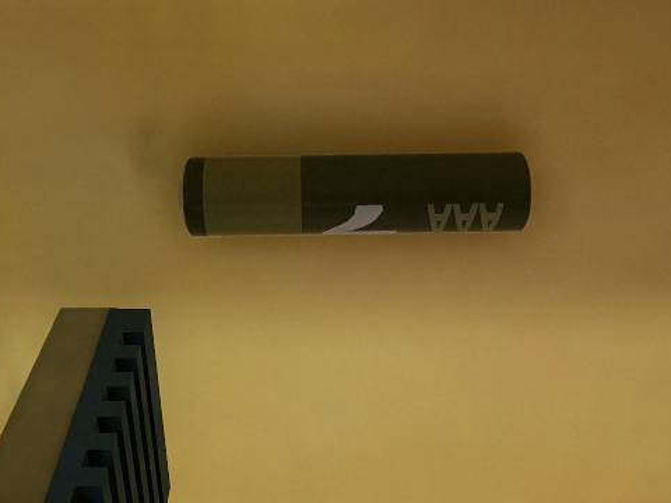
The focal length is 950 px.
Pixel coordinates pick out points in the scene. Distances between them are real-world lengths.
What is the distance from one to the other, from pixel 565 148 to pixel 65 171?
0.218 ft

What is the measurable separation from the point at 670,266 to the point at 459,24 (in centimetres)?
4.8

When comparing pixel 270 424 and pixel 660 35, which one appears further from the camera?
pixel 270 424

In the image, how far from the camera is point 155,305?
0.452 feet

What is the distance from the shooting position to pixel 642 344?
0.143 meters

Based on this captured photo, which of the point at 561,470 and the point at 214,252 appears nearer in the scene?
the point at 214,252

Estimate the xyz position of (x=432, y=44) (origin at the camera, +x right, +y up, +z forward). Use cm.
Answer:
(1.2, 2.6, 11.8)

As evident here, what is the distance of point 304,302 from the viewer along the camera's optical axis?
0.138m

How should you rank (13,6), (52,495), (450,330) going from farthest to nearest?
1. (450,330)
2. (13,6)
3. (52,495)

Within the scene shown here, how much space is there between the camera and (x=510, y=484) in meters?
0.157

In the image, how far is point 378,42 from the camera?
0.118 metres

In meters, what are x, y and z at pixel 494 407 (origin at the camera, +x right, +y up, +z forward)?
(0.025, -0.024, 0.149)

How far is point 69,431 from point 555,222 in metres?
0.077

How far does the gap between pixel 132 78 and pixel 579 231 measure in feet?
0.209

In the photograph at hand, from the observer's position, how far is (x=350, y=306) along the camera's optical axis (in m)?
0.139

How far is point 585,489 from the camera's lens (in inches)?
6.24

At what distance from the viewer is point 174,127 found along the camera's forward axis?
4.86 inches
